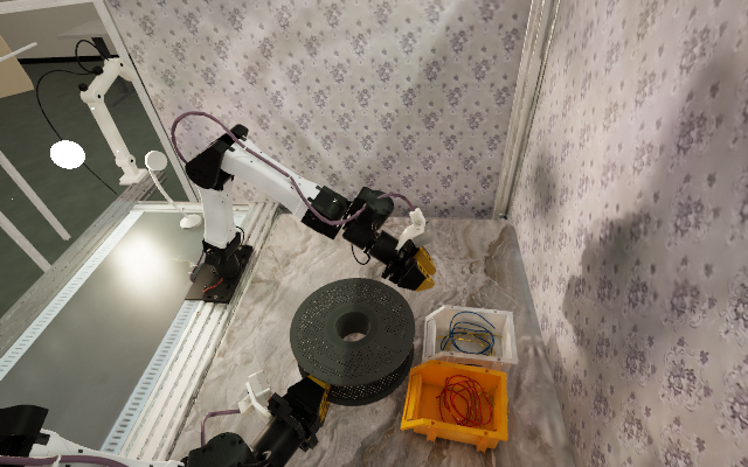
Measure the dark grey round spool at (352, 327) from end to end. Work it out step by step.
Real size: about 20.7 cm
Edge pixels: (352, 277), (352, 405)
Size in pixels = 405 - 277 = 128 px
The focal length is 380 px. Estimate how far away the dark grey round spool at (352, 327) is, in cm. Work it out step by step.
Depth = focal length * real size / size in pixels = 380 * 20.7 / 128 = 61.5 cm
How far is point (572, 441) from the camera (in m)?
0.677
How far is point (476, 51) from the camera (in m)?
0.893
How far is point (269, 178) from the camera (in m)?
0.709
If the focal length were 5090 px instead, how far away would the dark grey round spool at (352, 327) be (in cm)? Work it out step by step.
Depth = focal length * real size / size in pixels = 5090 * 20.7 / 128 = 823.1 cm
